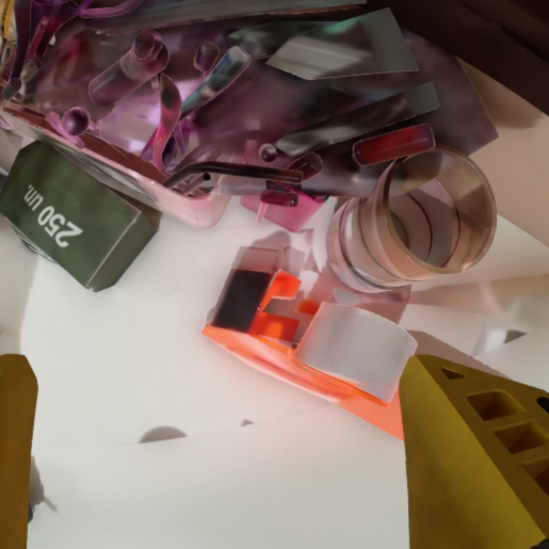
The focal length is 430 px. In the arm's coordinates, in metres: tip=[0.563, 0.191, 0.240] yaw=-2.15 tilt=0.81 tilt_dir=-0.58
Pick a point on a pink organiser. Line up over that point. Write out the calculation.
Pink organiser: pixel (304, 145)
Going straight down, the gripper lands at: (222, 331)
Offset right in the image ≈ 0.050 m
Offset up in the image ≈ 0.112 m
Image right, in the arm's axes = (cos(yaw), sin(yaw)) = (cos(-2.15), sin(-2.15)) = (-0.547, -0.837)
Image up, in the arm's axes = (-sin(yaw), cos(yaw)) = (0.837, -0.547)
Move = offset right * image right + offset up * image up = 0.050 * (-0.547, -0.837) + 0.112 * (0.837, -0.547) = (0.066, -0.103) m
New position = tip + move = (0.563, 0.191) + (0.066, -0.103) = (0.629, 0.088) m
Length of the move = sqrt(0.066^2 + (-0.103)^2) = 0.122 m
Already lined up (within 0.02 m)? 0.122 >= 0.02, so no
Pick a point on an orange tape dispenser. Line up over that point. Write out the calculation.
Orange tape dispenser: pixel (326, 364)
Going straight down, the gripper lands at: (222, 331)
Offset right in the image ≈ 0.071 m
Offset up in the image ≈ -0.021 m
Image right, in the arm's axes = (cos(yaw), sin(yaw)) = (cos(-2.15), sin(-2.15)) = (-0.547, -0.837)
Image up, in the arm's axes = (-sin(yaw), cos(yaw)) = (0.837, -0.547)
Move = offset right * image right + offset up * image up = 0.071 * (-0.547, -0.837) + (-0.021) * (0.837, -0.547) = (-0.056, -0.048) m
New position = tip + move = (0.563, 0.191) + (-0.056, -0.048) = (0.507, 0.143) m
Length of the move = sqrt((-0.056)^2 + (-0.048)^2) = 0.074 m
Already lined up (within 0.02 m)? 0.074 >= 0.02, so no
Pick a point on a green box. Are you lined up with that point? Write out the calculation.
Green box: pixel (33, 193)
Going straight down, the gripper lands at: (222, 331)
Offset right in the image ≈ -0.146 m
Offset up in the image ≈ 0.101 m
Image right, in the arm's axes = (cos(yaw), sin(yaw)) = (cos(-2.15), sin(-2.15)) = (-0.547, -0.837)
Image up, in the arm's axes = (-sin(yaw), cos(yaw)) = (0.837, -0.547)
Move = offset right * image right + offset up * image up = -0.146 * (-0.547, -0.837) + 0.101 * (0.837, -0.547) = (0.164, 0.067) m
New position = tip + move = (0.563, 0.191) + (0.164, 0.067) = (0.727, 0.258) m
Length of the move = sqrt(0.164^2 + 0.067^2) = 0.177 m
Lined up (within 0.02 m)? 0.177 >= 0.02, so no
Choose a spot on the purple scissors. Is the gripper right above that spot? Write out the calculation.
Purple scissors: pixel (57, 4)
Going straight down, the gripper lands at: (222, 331)
Offset right in the image ≈ -0.118 m
Offset up in the image ≈ 0.220 m
Image right, in the arm's axes = (cos(yaw), sin(yaw)) = (cos(-2.15), sin(-2.15)) = (-0.547, -0.837)
Image up, in the arm's axes = (-sin(yaw), cos(yaw)) = (0.837, -0.547)
Move = offset right * image right + offset up * image up = -0.118 * (-0.547, -0.837) + 0.220 * (0.837, -0.547) = (0.249, -0.022) m
New position = tip + move = (0.563, 0.191) + (0.249, -0.022) = (0.812, 0.169) m
Length of the move = sqrt(0.249^2 + (-0.022)^2) = 0.250 m
Lined up (within 0.02 m)? 0.250 >= 0.02, so no
